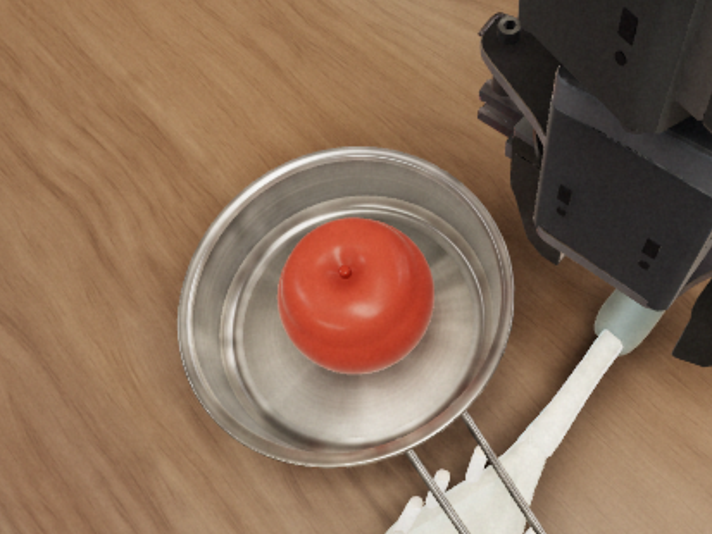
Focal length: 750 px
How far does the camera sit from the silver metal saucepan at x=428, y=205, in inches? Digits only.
9.5

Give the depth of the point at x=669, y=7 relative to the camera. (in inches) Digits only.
3.0

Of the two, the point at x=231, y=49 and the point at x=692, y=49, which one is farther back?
point at x=231, y=49

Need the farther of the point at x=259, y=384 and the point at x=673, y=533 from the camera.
point at x=259, y=384

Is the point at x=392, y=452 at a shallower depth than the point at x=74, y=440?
yes

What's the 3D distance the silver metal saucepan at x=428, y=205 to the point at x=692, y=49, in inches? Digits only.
6.4

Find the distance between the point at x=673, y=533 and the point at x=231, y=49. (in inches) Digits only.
9.0

